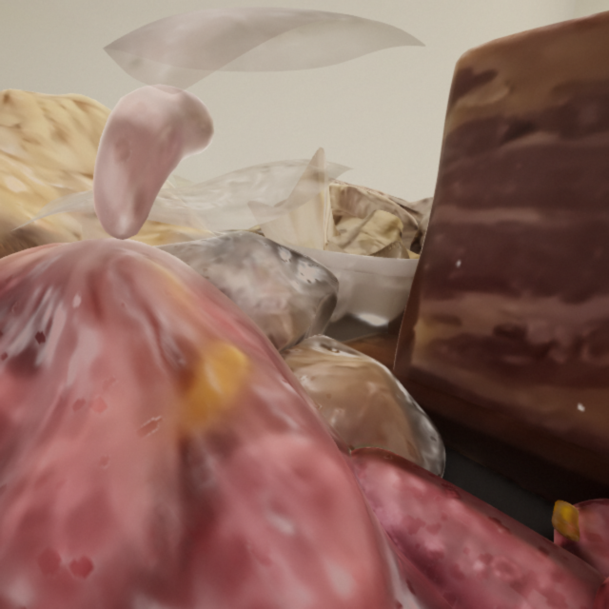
**Question:** Need to know if the surface at (455, 550) is further from the camera than the surface at (302, 241). Answer yes or no.
**Answer:** No

**Question:** Can you tell how far the surface at (528, 245) is from the camera? A rough figure will do. Answer in a sentence.
**Answer:** From the viewpoint of this photo, the surface at (528, 245) is 16 cm away.

**Question:** Please report the distance between the lens and the surface at (55, 114). A rough figure will do. Answer in a sentence.
**Answer:** The depth at the surface at (55, 114) is 27 cm.

**Question:** The surface at (55, 114) from the surface at (455, 550), distance? A rough figure will do. Answer in a sentence.
**Answer:** In the real scene, the surface at (55, 114) and the surface at (455, 550) are separated by 37 cm, point to point.

**Question:** Order the surface at (472, 472) and the surface at (63, 312) by distance to the camera: which is closest? Answer in a sentence.
**Answer:** Out of the surface at (472, 472) and the surface at (63, 312), closest to the camera is the surface at (63, 312).

**Question:** How far away from the viewer does the surface at (60, 267) sit? A rough figure will do. Answer in a sentence.
**Answer:** Measured from the camera, the surface at (60, 267) is 10 cm away.

**Question:** How far are the surface at (302, 241) and the surface at (528, 245) from each other? A rough figure will do. Answer in a sentence.
**Answer:** Taking depth into account, the surface at (302, 241) and the surface at (528, 245) are 22 cm apart.

